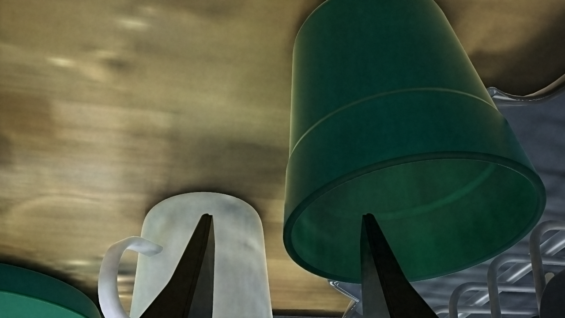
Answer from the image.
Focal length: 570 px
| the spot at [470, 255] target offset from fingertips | right 0.061 metres, down 0.022 metres, forward 0.014 metres |
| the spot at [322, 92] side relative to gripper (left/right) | right |
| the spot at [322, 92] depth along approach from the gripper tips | 0.022 metres |
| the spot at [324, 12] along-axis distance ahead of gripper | 0.056 metres |
